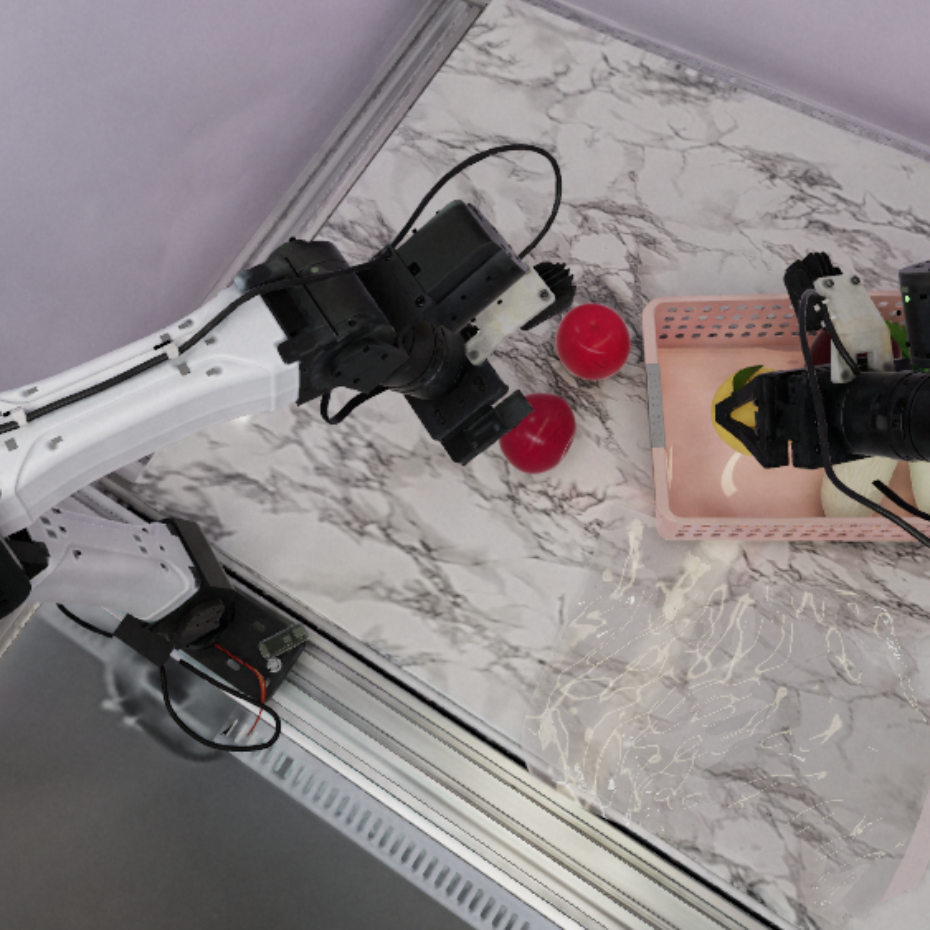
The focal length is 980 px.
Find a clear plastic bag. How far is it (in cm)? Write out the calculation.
Position in the image: (694, 727)
Edges: (702, 848), (810, 581)
Apparent size = √((810 - 702)² + (848 - 581)²) = 288 px
True size ≈ 24.6 cm
Distance from the camera = focal length × true size / apparent size = 980 × 24.6 / 288 = 83.7 cm
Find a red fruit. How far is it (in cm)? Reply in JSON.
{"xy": [590, 336], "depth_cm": 89.3}
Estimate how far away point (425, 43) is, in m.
1.16
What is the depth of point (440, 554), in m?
0.90
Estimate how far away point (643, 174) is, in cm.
101.6
